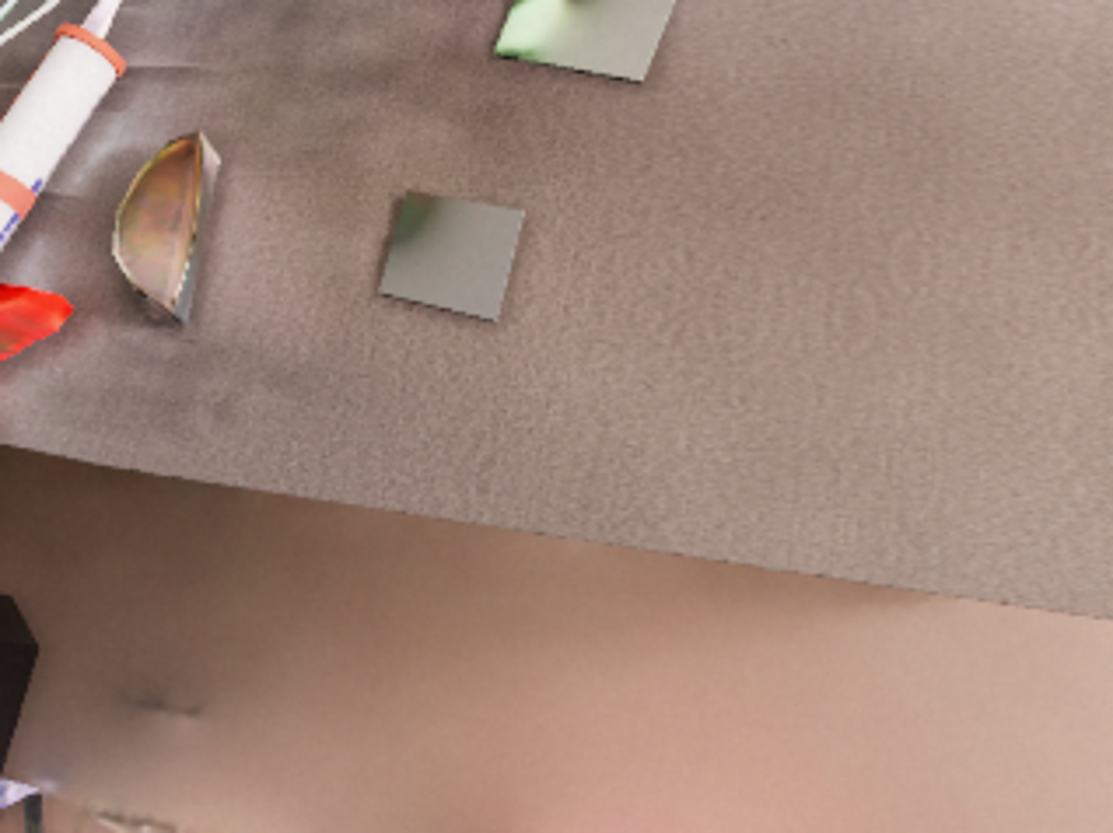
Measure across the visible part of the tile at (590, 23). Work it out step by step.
Real size ≈ 12.2 cm
Opposite edges: (511, 9), (661, 37)
Apparent size = sqrt((661 - 511)^2 + (37 - 9)^2) = 153 px
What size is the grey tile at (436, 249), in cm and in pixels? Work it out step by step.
Real size ≈ 9.0 cm
Opposite edges: (392, 239), (510, 267)
Apparent size = sqrt((510 - 392)^2 + (267 - 239)^2) = 121 px
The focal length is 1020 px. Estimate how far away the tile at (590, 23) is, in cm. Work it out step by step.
Depth = focal length * real size / apparent size = 1020 * 12.2 / 153 = 81.3 cm
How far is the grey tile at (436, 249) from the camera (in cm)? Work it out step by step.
Depth = focal length * real size / apparent size = 1020 * 9.0 / 121 = 75.9 cm
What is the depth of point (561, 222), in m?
0.746
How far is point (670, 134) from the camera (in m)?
0.767
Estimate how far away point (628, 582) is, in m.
1.387
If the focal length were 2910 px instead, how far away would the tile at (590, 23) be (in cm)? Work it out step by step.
Depth = focal length * real size / apparent size = 2910 * 12.2 / 153 = 232.0 cm
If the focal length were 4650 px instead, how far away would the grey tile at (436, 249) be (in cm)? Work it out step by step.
Depth = focal length * real size / apparent size = 4650 * 9.0 / 121 = 345.9 cm
